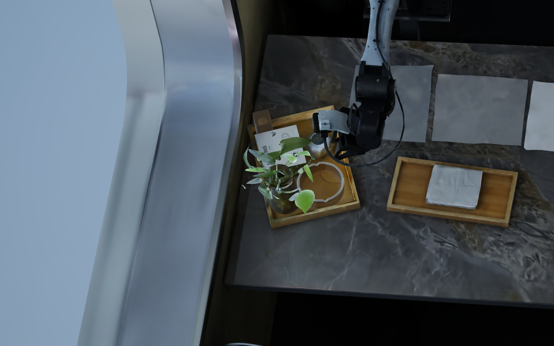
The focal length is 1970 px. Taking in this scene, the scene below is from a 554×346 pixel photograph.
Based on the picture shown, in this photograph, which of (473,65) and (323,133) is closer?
(323,133)

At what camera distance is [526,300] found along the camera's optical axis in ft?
14.293

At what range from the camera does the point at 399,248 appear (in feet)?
14.643

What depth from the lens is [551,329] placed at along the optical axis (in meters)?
5.115

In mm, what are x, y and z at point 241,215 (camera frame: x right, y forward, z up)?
(-81, 4555, -98)

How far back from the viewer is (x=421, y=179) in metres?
4.542

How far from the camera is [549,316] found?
5.137m

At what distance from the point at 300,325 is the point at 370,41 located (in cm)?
112.8

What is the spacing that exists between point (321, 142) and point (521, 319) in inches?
35.08

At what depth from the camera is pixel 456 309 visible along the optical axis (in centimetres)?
515.3

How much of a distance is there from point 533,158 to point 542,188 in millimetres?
84

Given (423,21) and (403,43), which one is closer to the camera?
(403,43)

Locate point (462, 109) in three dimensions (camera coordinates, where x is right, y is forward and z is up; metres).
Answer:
(0.435, 4.643, 0.149)

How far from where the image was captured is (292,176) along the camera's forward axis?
14.592ft

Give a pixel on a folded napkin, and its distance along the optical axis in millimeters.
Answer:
(451, 192), 4495 millimeters

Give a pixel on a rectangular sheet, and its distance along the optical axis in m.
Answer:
[475, 121], 4.621 m

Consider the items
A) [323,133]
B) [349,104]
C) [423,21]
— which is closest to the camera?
[323,133]

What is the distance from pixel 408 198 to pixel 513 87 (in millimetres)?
394

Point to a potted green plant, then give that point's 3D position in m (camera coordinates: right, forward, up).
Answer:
(282, 200), at (0.012, 4.499, -0.063)

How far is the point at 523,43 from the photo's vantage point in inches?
200.56

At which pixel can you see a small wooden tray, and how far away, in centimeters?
[415,190], 452.8 centimeters
